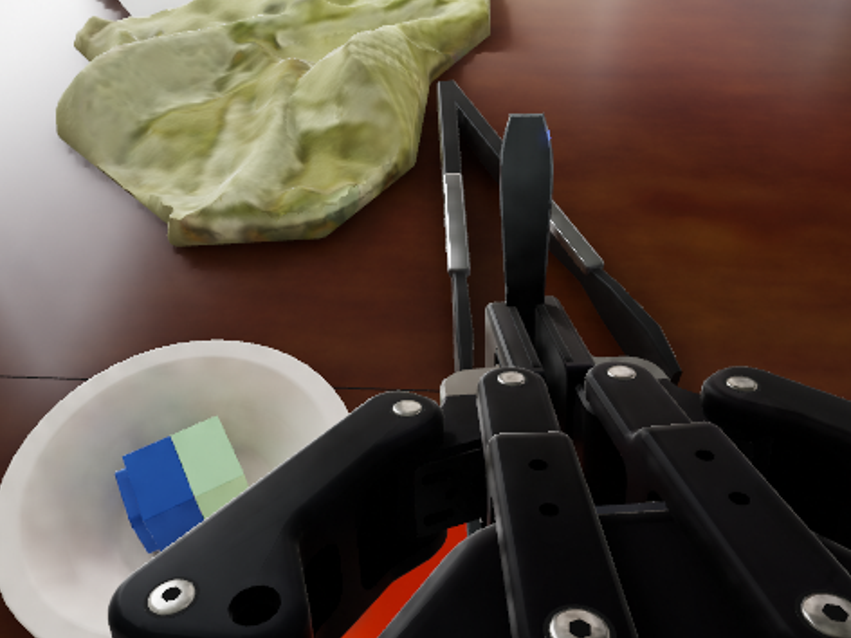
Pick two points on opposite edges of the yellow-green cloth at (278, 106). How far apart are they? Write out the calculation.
Real span ≈ 28.5 cm
Endpoints: (88, 160), (466, 53)
Apparent span = √((466 − 88)² + (160 − 53)²) = 393 px
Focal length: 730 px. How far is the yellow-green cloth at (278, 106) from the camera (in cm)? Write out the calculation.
Distance = focal length × real span / apparent span = 730 × 28.5 / 393 = 52.9 cm
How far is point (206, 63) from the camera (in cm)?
53.5
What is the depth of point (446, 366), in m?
0.356
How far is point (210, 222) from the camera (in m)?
0.412
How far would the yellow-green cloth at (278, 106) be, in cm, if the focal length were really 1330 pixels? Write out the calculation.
Distance = focal length × real span / apparent span = 1330 × 28.5 / 393 = 96.5 cm
